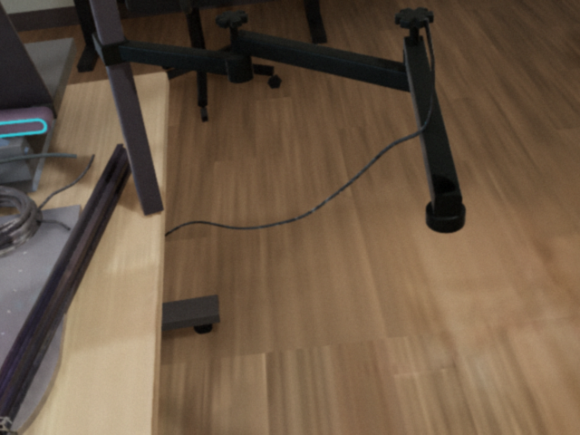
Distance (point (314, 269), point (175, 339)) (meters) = 0.44
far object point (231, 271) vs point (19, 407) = point (231, 271)
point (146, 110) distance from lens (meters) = 1.38
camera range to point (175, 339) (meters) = 1.92
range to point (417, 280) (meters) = 2.01
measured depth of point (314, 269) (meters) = 2.09
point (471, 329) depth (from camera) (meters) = 1.84
